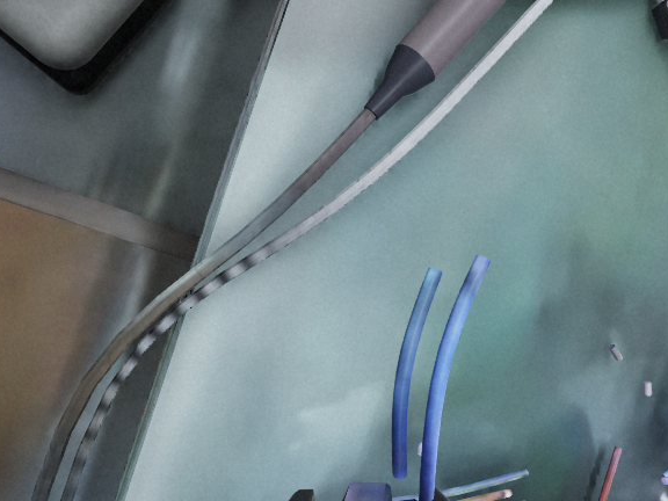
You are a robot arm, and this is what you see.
Input: lateral/vertical alignment correction for the thin grey cord at (x=416, y=135)
In centimeters, please. Reply in plain English.
Output: Move 1.7 centimetres right and 5.5 centimetres up.
Input: What left-right shift would put the TCP in line with the soldering iron at (x=421, y=46), in centimeters? Reply in plain English.
Output: Approximately 1.7 centimetres right.
Input: how much do we shift the wrist sideways to center the fingers on the cable at (x=99, y=370)
In centimeters, please. Reply in plain English.
Output: For the cable at (x=99, y=370): 7.4 centimetres left.
Input: How far forward is the thin grey cord at (x=416, y=135), measured from the fingertips along where the gripper points, in centimeters? Reply in plain English.
Output: Something like 9.4 centimetres.
